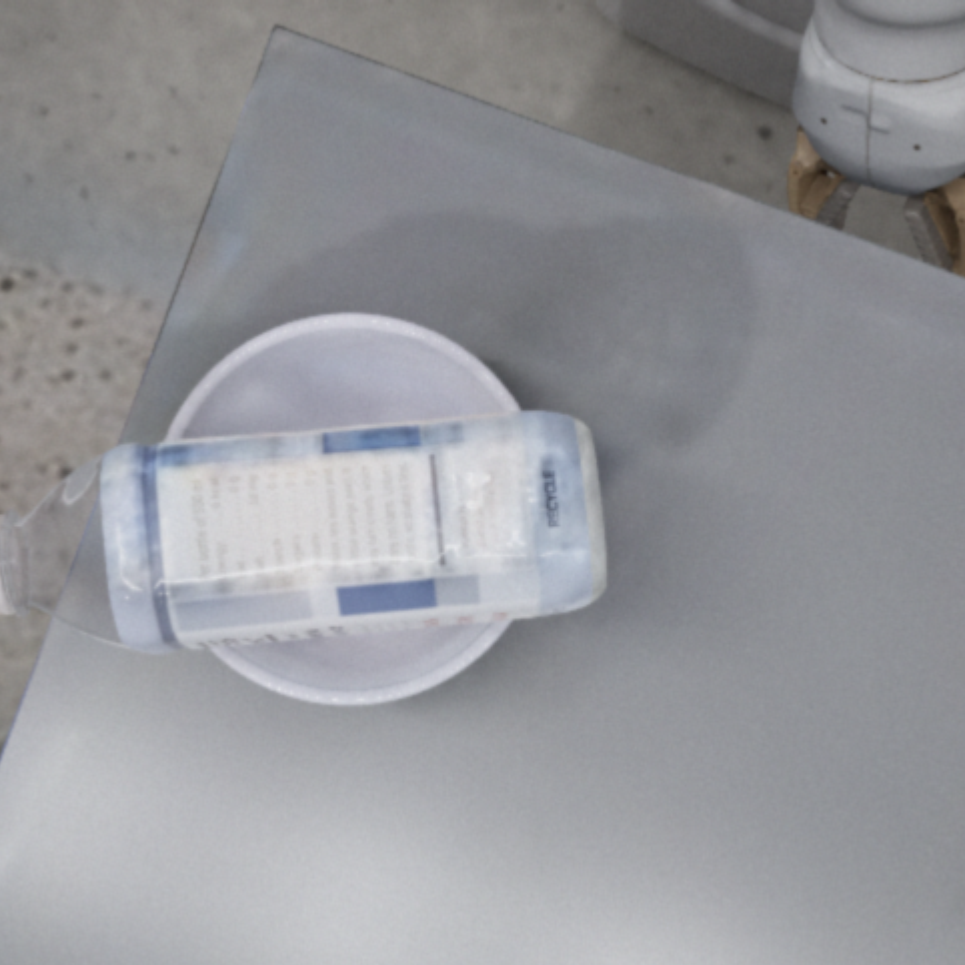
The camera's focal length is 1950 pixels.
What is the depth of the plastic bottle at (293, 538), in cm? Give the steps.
True size ≈ 6.2 cm
Opposite edges: (284, 432), (302, 638)
Apparent size = √((302 − 284)² + (638 − 432)²) = 207 px
Distance = focal length × true size ÷ apparent size = 1950 × 6.2 ÷ 207 = 58.4 cm
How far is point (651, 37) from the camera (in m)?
1.55
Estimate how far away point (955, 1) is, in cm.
75.4
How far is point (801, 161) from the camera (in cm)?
89.4
